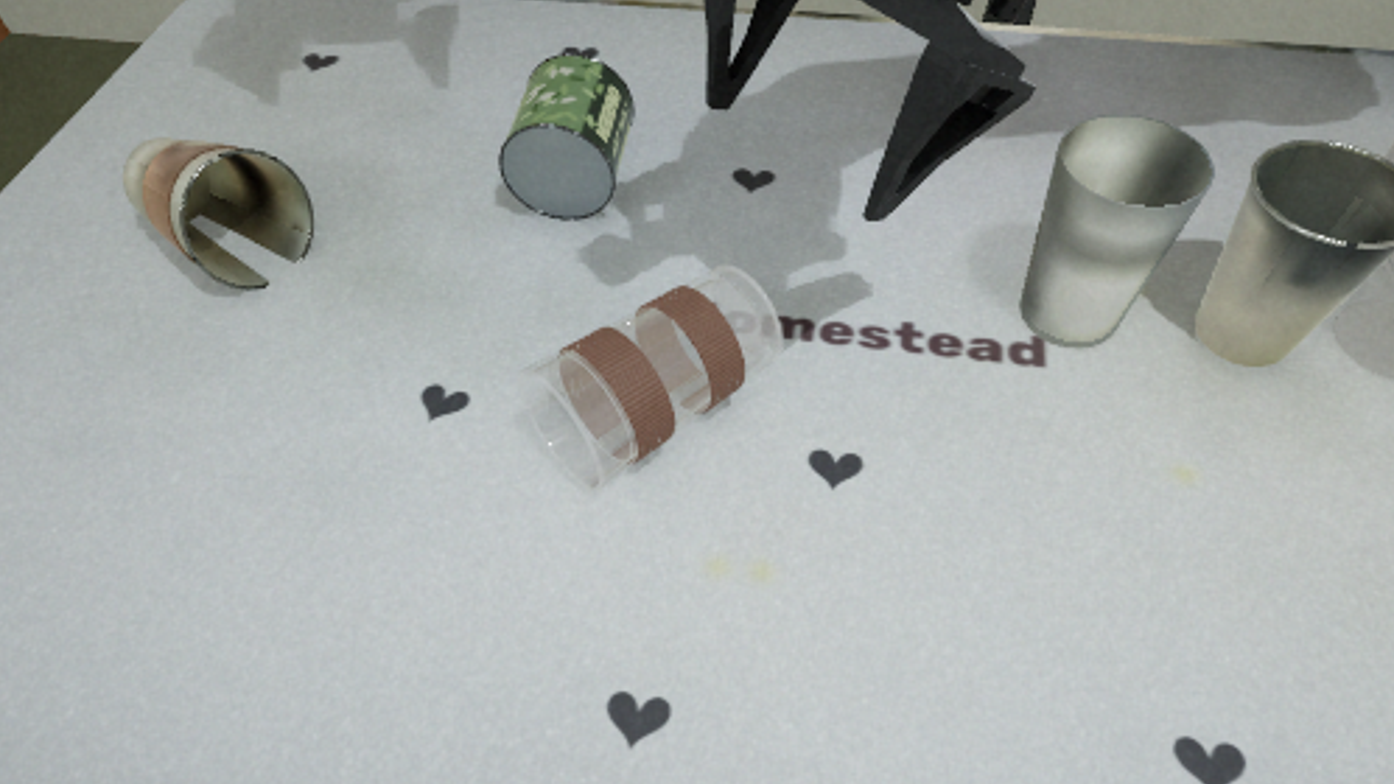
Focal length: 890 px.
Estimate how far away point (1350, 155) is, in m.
0.457
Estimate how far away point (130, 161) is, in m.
0.558
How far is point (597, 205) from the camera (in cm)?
58.4
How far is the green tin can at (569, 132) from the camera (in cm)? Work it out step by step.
Actual span ~ 10.4 cm
Endpoints: (542, 215), (594, 59)
Span in pixels = sqrt((594 - 542)**2 + (215 - 59)**2) = 164 px
Distance from the camera = focal length * actual span / span in pixels = 890 * 10.4 / 164 = 56.4 cm
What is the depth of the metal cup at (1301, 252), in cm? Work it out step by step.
Actual span ~ 7.3 cm
Endpoints: (1246, 192), (1344, 299)
Span in pixels = sqrt((1344 - 1246)**2 + (299 - 192)**2) = 145 px
Distance from the camera = focal length * actual span / span in pixels = 890 * 7.3 / 145 = 44.8 cm
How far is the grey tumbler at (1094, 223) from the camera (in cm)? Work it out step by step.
Actual span ~ 6.9 cm
Endpoints: (1047, 192), (1158, 265)
Span in pixels = sqrt((1158 - 1047)**2 + (265 - 192)**2) = 133 px
Distance from the camera = focal length * actual span / span in pixels = 890 * 6.9 / 133 = 46.2 cm
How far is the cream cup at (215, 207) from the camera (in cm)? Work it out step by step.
Actual span ~ 7.8 cm
Endpoints: (176, 247), (269, 154)
Span in pixels = sqrt((269 - 176)**2 + (247 - 154)**2) = 132 px
Distance from the camera = focal length * actual span / span in pixels = 890 * 7.8 / 132 = 52.6 cm
